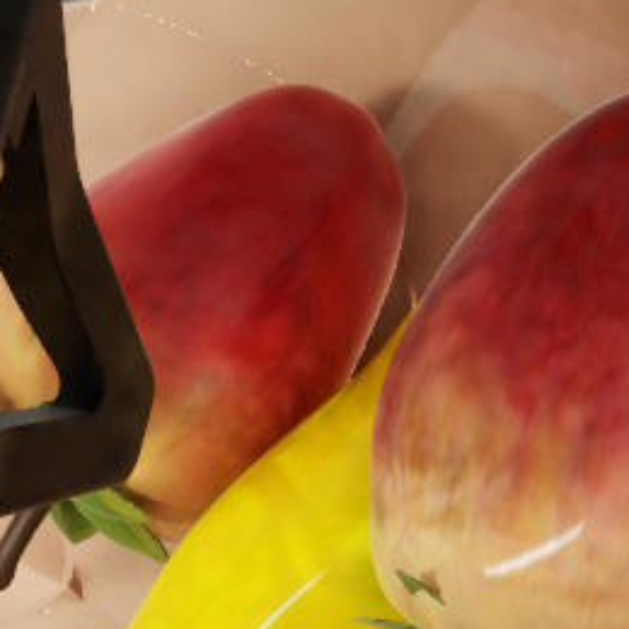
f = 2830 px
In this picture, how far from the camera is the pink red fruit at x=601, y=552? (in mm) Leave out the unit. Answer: 329
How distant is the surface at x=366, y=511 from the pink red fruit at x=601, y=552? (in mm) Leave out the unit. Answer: 54
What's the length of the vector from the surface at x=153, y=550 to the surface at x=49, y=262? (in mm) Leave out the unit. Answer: 116
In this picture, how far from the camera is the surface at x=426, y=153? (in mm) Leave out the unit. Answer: 436
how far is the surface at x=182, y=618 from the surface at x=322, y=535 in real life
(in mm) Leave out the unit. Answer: 22
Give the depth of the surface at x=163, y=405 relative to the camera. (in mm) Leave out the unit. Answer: 386
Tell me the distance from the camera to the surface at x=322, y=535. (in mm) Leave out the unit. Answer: 377
